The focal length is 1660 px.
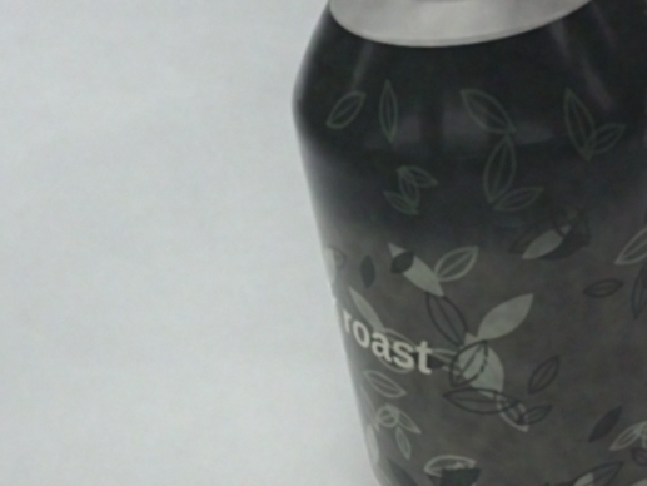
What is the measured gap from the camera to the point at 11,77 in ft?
1.700

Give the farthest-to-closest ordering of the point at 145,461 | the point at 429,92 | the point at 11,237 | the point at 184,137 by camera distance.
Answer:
the point at 184,137, the point at 11,237, the point at 145,461, the point at 429,92

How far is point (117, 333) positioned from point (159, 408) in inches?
1.32

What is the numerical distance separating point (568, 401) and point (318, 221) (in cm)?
5.1

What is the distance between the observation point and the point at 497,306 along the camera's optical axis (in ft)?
0.857

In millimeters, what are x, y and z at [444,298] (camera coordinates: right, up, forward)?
(19, -9, 263)

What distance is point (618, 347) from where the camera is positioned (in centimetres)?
26.9

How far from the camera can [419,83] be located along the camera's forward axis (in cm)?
25.0

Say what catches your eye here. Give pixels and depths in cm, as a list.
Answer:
- dark bottle (483, 147): 24.7 cm

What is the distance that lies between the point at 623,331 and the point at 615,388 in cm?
1.1

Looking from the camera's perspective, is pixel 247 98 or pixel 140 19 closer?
pixel 247 98

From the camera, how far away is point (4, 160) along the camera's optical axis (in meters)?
0.472

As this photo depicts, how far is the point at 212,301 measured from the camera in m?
0.392

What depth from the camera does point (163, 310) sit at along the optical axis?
0.393 meters

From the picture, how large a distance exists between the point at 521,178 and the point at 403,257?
2.5cm

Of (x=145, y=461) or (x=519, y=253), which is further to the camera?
(x=145, y=461)

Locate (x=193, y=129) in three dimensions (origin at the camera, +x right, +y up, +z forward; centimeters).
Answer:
(-3.7, 3.2, 46.6)

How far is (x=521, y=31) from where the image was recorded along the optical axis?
0.811 feet
